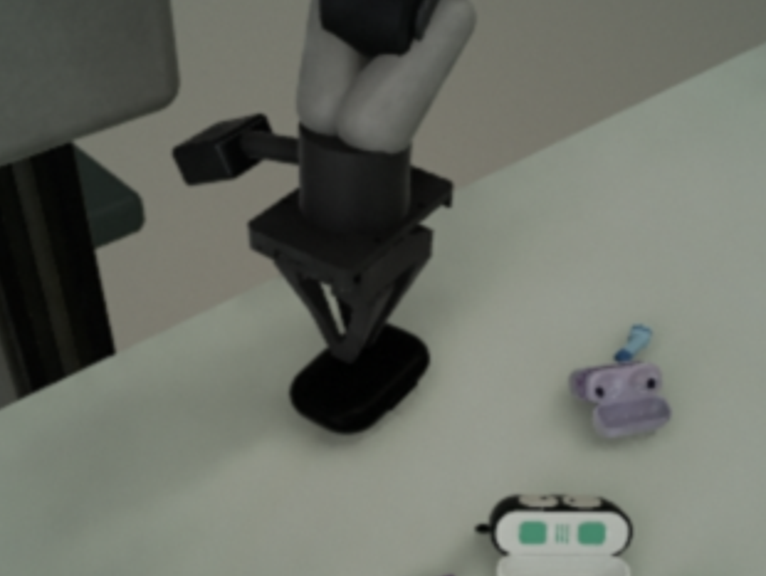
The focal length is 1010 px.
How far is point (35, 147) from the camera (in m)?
0.650
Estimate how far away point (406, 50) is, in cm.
46.2
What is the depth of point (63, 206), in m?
0.832
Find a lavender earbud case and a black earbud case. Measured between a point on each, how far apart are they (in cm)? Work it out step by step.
Lavender earbud case: pixel (616, 391), depth ≈ 60.2 cm
Black earbud case: pixel (557, 527), depth ≈ 51.3 cm
Offset across the image ≈ 8.6 cm
Depth offset = 60.2 - 51.3 = 8.9 cm
Distance = sqrt(offset across the image^2 + depth offset^2) = sqrt(8.6^2 + 8.9^2) = 12.4 cm
